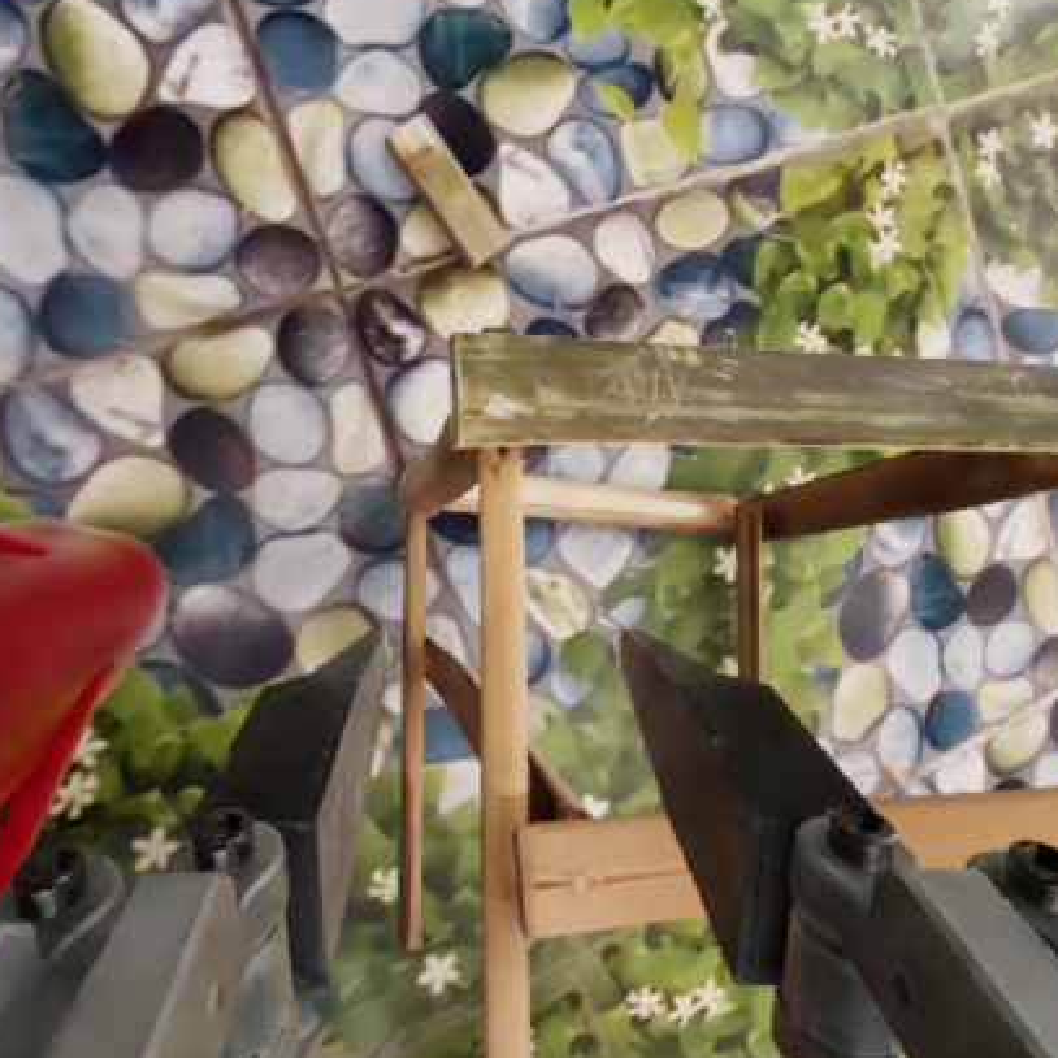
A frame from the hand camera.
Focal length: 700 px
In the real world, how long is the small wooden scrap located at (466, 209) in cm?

7.8 cm.

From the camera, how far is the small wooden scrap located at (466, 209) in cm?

36.6 cm.

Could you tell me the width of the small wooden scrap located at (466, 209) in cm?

2.6 cm.

